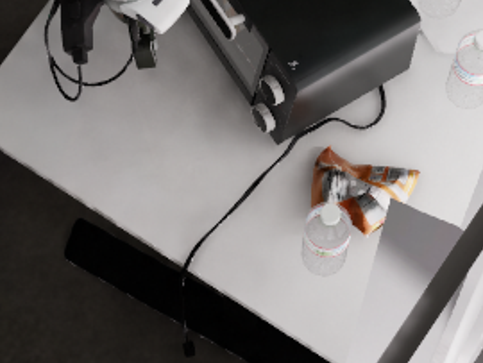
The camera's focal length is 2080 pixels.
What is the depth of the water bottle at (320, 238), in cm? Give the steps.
True span ≈ 6.1 cm
Endpoints: (304, 235), (348, 243)
Apparent span = √((348 − 304)² + (243 − 235)²) = 45 px
Distance from the camera = focal length × true span ÷ apparent span = 2080 × 6.1 ÷ 45 = 282.0 cm
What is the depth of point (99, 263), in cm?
369.7
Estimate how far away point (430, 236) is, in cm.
134.0
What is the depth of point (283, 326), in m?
2.907
